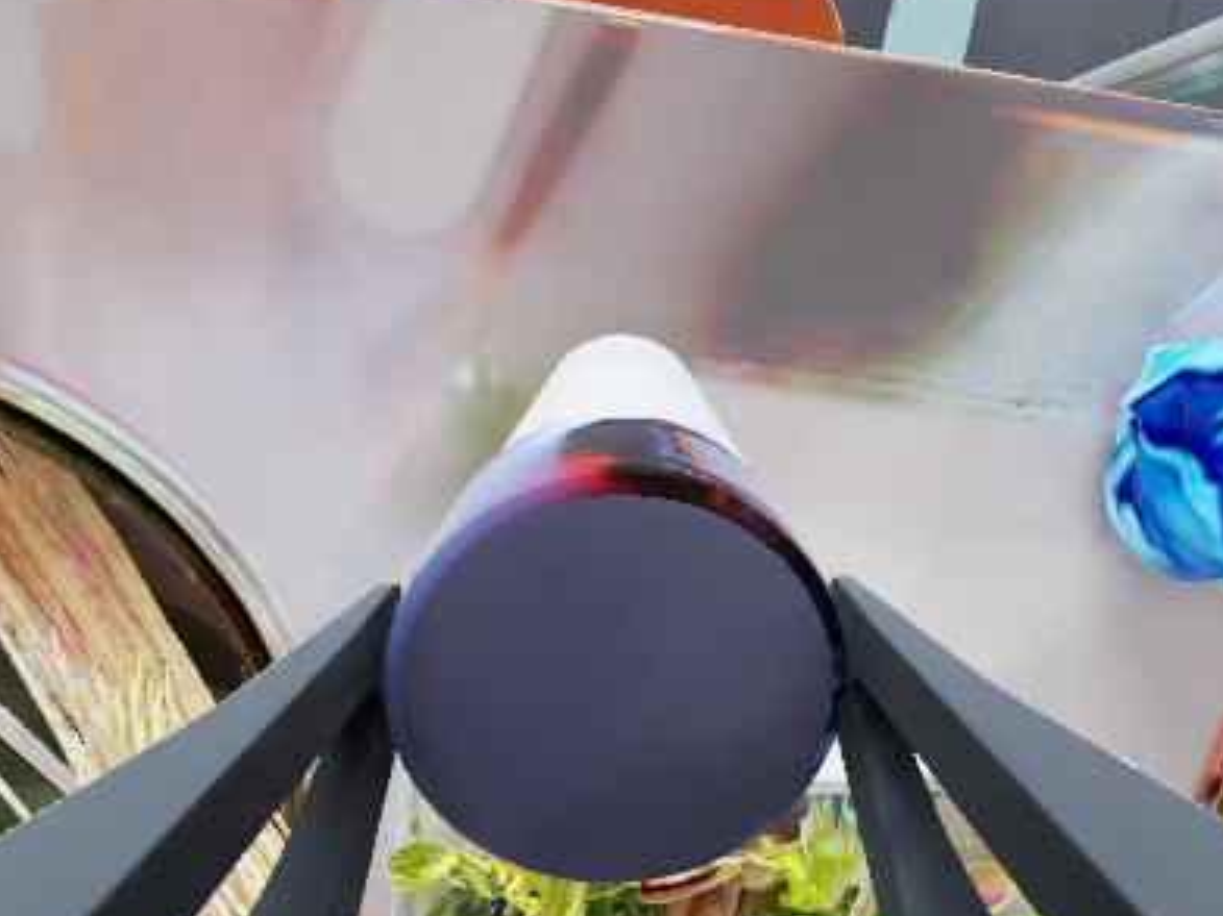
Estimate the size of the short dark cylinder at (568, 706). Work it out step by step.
Physical size ≈ 6.3 cm
Opposite edges: (450, 825), (772, 503)
Apparent size = √((772 − 450)² + (825 − 503)²) = 455 px
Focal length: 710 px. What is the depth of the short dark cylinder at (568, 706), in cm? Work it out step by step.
Depth = focal length × physical size / apparent size = 710 × 6.3 / 455 = 9.8 cm
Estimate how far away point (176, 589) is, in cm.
36.0
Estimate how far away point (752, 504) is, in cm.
9.4
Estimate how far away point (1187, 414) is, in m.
0.266
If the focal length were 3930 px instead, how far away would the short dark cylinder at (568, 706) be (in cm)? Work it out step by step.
Depth = focal length × physical size / apparent size = 3930 × 6.3 / 455 = 54.4 cm
